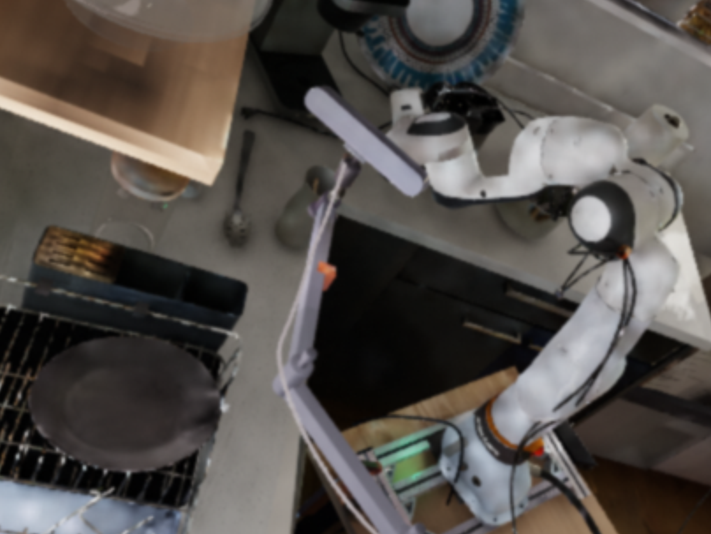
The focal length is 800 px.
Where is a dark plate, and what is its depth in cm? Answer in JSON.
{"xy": [169, 388], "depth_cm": 111.2}
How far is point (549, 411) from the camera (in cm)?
132.9
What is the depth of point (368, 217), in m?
1.722
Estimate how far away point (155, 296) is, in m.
1.121
